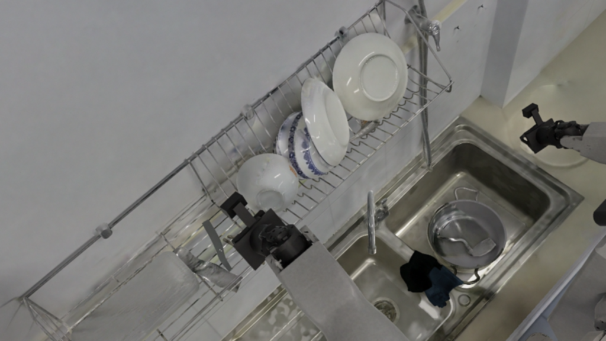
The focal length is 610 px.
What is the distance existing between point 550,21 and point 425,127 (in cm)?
58.3

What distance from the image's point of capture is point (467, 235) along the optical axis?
2189 mm

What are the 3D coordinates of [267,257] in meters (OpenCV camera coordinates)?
(-0.060, 0.149, 1.037)

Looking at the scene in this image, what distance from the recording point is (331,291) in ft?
3.058

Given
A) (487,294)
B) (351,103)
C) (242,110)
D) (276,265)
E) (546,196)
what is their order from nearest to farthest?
(276,265) < (242,110) < (351,103) < (487,294) < (546,196)

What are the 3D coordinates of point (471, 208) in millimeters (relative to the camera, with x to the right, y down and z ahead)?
(609, 138, 2192)

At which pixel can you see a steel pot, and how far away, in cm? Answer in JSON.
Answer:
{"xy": [473, 214], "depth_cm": 221.2}

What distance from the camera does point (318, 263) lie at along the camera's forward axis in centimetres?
96.5

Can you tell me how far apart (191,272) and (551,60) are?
5.464ft

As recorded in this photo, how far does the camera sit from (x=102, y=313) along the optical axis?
1251 millimetres

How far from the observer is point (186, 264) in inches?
51.85

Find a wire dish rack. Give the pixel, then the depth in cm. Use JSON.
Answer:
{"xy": [106, 232], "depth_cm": 120.5}

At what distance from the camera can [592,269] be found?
1117 millimetres

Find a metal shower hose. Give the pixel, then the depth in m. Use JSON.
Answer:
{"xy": [424, 116], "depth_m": 1.838}

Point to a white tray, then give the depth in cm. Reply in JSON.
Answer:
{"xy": [148, 296], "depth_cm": 125.4}

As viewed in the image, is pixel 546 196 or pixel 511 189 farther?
pixel 511 189

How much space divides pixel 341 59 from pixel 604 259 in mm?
683

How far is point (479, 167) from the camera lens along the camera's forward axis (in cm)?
223.1

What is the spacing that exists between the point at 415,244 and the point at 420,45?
0.840 metres

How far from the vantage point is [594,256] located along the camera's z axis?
1083mm

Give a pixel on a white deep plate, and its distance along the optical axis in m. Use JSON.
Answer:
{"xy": [333, 143], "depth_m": 1.292}

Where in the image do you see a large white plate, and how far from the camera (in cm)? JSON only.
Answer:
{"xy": [383, 67], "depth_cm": 140.4}
